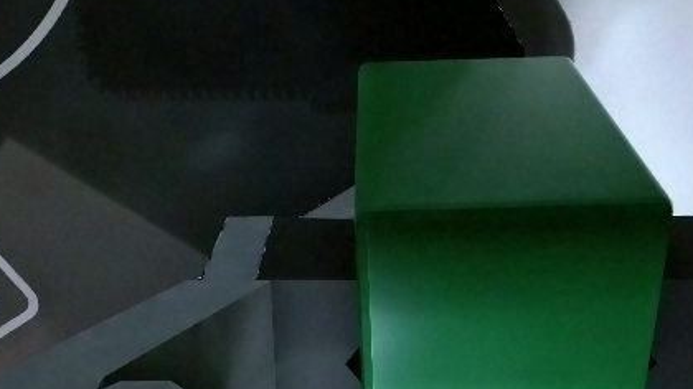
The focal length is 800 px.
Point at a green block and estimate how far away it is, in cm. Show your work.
Position in the image: (452, 224)
Opposite edges: (355, 242), (668, 242)
Size in the image = 668 - 355 = 313 px
Physical size: about 2.5 cm
Distance = focal length * physical size / size in the image = 800 * 2.5 / 313 = 6.4 cm
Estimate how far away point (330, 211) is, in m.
0.139
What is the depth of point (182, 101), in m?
0.133
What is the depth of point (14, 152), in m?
0.136
